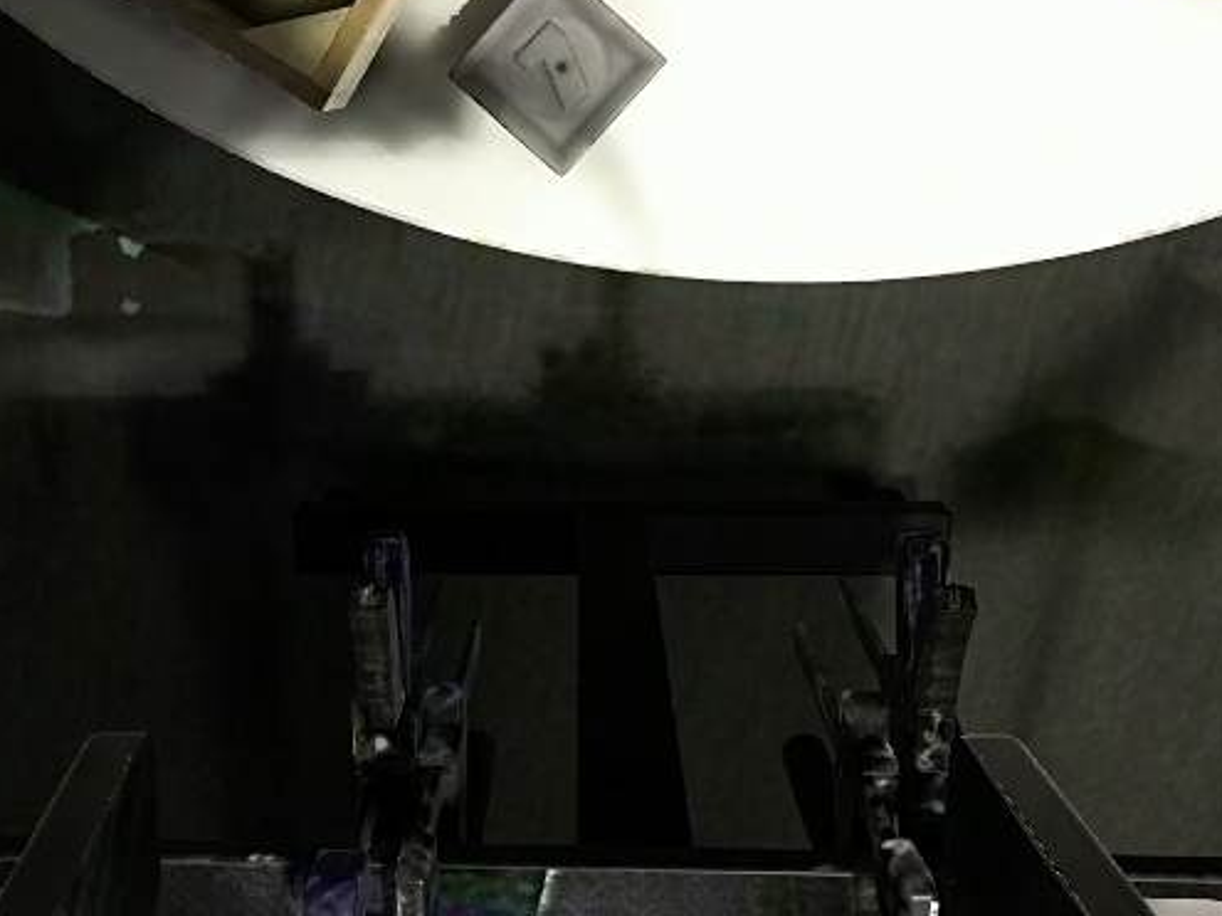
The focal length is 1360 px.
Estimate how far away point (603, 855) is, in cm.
53.9
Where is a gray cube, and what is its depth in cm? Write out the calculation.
Pixel: (539, 95)
Endpoints: (503, 125), (609, 7)
Apparent size = √((609 - 503)² + (125 - 7)²) = 159 px
Physical size ≈ 5.4 cm
Distance = focal length × physical size / apparent size = 1360 × 5.4 / 159 = 46.2 cm
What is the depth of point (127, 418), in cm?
135.0
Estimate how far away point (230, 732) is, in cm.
141.3
